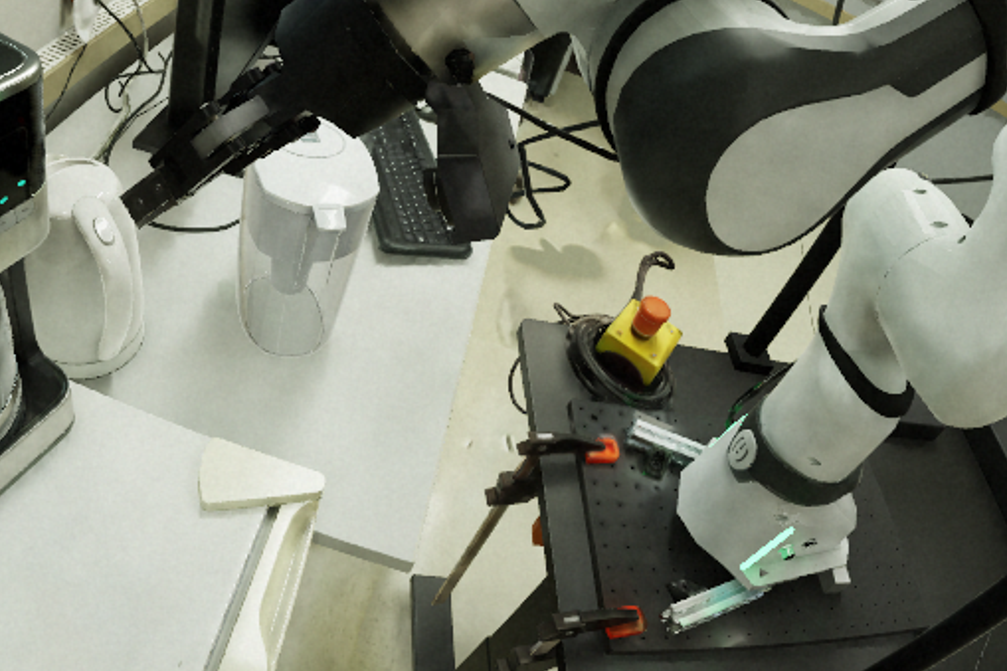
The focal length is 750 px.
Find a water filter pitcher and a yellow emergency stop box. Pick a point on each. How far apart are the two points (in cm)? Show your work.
Water filter pitcher: at (291, 289), depth: about 82.6 cm
Yellow emergency stop box: at (643, 323), depth: about 85.8 cm
Offset across the image: about 40.7 cm
Depth offset = 85.8 - 82.6 = 3.2 cm
Total distance = sqrt(offset across the image^2 + depth offset^2) = sqrt(40.7^2 + 3.2^2) = 40.8 cm
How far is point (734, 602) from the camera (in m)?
0.651
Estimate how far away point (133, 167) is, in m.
1.120
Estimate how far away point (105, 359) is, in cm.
80.0
